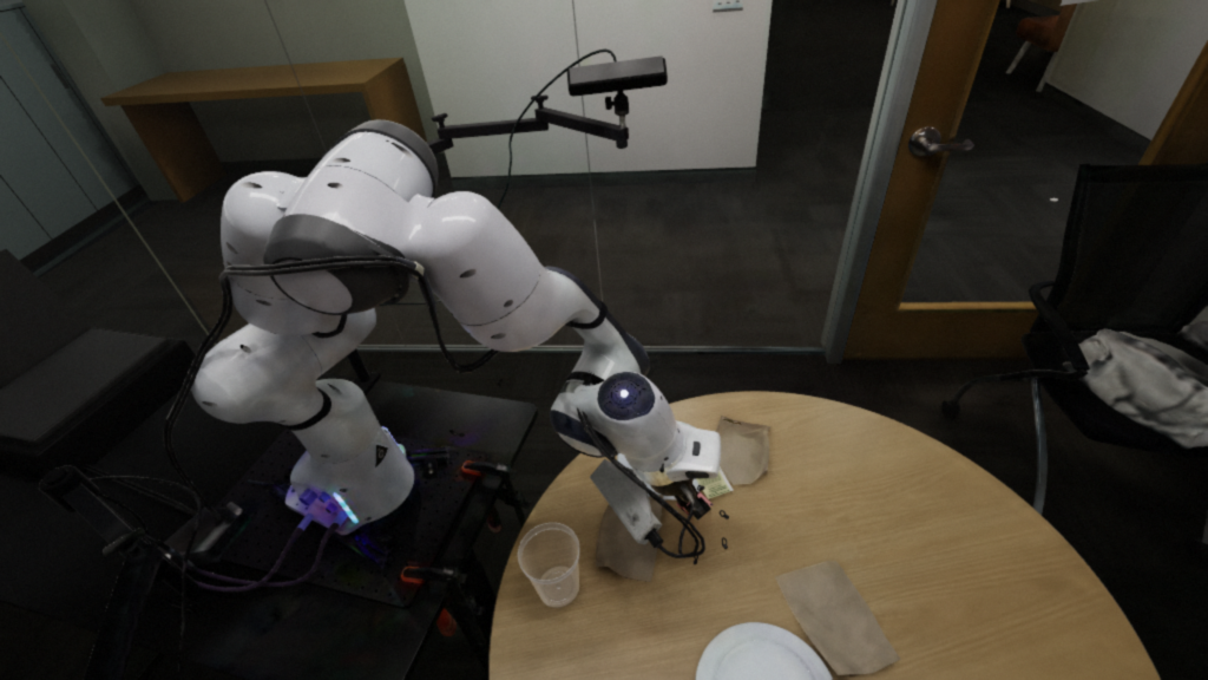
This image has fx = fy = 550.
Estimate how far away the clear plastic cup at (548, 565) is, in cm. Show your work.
True size: about 12.6 cm
Edge pixels: (548, 523), (548, 605)
Apparent size = 605 - 523 = 82 px
Depth = focal length * true size / apparent size = 550 * 12.6 / 82 = 84.5 cm
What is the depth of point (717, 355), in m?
2.351
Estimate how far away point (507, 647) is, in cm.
81.5
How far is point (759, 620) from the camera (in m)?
0.815
